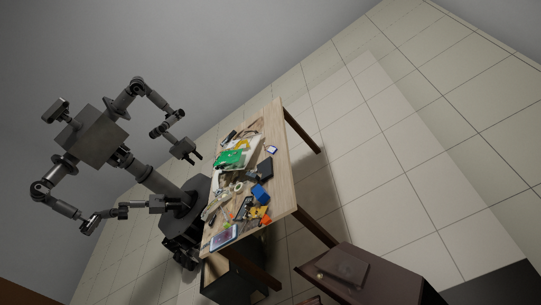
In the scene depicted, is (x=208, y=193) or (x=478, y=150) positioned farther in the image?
(x=208, y=193)

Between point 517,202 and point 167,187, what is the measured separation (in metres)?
2.002

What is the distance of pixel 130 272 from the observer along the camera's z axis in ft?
10.282

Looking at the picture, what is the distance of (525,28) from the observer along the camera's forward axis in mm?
1646

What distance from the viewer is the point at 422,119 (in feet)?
6.579

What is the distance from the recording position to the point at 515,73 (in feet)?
5.867

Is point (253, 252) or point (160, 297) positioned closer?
point (253, 252)

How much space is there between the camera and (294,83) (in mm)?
3463

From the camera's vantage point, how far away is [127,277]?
10.240ft

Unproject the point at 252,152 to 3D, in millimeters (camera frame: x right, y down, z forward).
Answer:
(-100, 1, 1866)

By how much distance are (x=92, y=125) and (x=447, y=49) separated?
2.280m

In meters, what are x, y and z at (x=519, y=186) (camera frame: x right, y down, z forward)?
(1.037, 0.140, 1.416)

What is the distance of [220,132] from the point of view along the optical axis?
3887mm

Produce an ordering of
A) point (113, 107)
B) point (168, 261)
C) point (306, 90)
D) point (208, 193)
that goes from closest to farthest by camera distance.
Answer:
point (113, 107)
point (208, 193)
point (168, 261)
point (306, 90)

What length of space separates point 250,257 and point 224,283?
0.251 metres

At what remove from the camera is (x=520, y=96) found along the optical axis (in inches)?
66.28

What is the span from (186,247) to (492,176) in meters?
1.949
